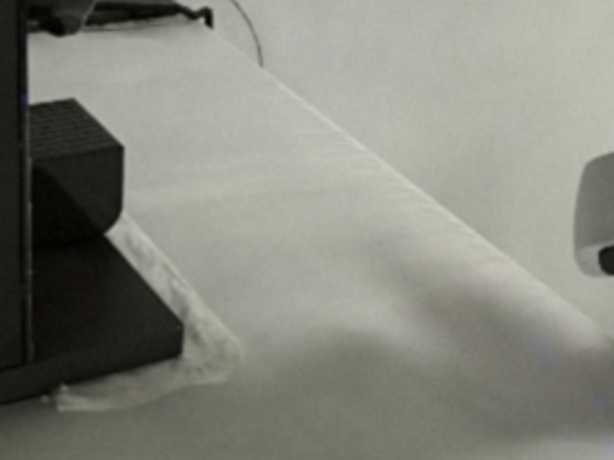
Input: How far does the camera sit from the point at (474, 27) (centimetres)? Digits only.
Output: 144.7
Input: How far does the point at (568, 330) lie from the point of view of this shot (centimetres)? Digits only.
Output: 74.6
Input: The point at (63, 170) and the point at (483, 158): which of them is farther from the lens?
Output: point at (483, 158)
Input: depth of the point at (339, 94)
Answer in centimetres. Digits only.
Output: 139.6
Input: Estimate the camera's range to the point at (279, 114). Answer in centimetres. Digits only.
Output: 97.2
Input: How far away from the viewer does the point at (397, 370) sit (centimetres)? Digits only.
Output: 69.9
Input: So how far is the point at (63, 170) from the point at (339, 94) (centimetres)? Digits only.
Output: 70.9
